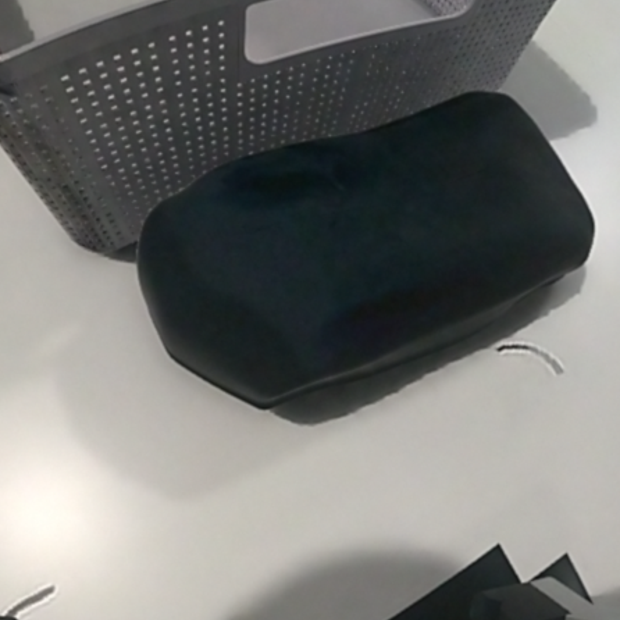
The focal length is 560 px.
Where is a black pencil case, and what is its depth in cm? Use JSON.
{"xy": [259, 292], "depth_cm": 17.3}
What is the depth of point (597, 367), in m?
0.226
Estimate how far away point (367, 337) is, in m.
0.178
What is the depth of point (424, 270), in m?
0.180
